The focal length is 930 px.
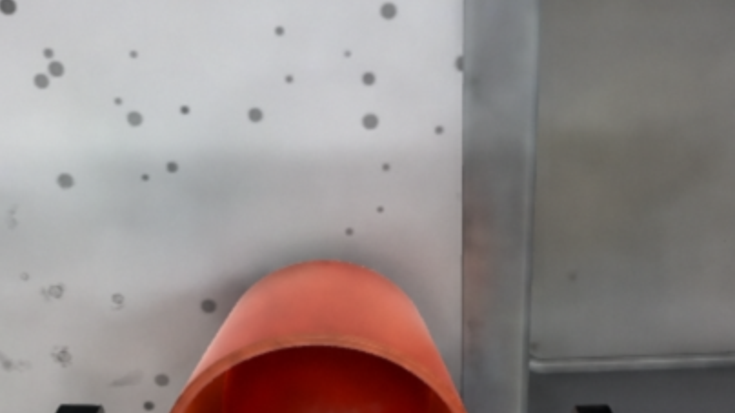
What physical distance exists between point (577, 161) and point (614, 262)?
0.035m

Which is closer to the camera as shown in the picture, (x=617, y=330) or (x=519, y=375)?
(x=519, y=375)

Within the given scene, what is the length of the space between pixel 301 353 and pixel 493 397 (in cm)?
5.8

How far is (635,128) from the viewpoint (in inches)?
10.01

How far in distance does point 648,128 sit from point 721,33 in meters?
0.031

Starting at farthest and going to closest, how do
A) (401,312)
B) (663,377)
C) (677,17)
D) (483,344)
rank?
(663,377) → (677,17) → (483,344) → (401,312)

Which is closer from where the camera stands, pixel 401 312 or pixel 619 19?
pixel 401 312

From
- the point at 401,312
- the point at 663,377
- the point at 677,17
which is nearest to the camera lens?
the point at 401,312

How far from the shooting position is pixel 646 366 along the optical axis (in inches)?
11.15

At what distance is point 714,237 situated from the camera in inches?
10.55

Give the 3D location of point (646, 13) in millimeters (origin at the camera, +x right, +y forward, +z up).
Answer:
(73, 241, 51)

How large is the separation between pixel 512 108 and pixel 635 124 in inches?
3.41

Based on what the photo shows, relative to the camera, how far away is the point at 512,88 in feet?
0.585

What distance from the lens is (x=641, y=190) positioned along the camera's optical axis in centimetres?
26.2

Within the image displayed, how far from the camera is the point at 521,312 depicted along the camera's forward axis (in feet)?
0.650

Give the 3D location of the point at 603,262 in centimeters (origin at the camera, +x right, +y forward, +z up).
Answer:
(6.9, 27.1, -1.6)

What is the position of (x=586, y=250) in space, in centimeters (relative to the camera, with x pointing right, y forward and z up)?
(6.4, 26.9, -1.3)

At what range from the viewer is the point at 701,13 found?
9.51 inches

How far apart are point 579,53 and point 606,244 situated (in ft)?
0.190

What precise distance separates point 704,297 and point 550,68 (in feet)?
0.285

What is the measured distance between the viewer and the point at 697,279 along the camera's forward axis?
0.897 feet

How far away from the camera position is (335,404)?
16.5cm
